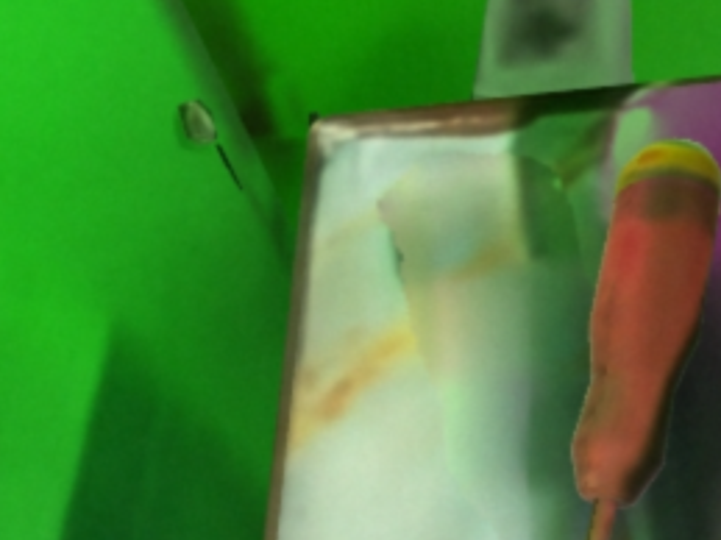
How far back from the lens is point (672, 357)? Report lengths in inches. Tell me briefly.
It's about 9 inches away.
Guess how far the red screwdriver at (630, 424) is from the lens. Report lengths in inches. Tell me briefly.
Approximately 9 inches.
distance camera point (633, 499)
Report lengths in inches. Tell me briefly.
9 inches or so.
Estimate the camera's range to point (613, 499). Report lengths in inches. Tell me briefly.
About 9 inches.
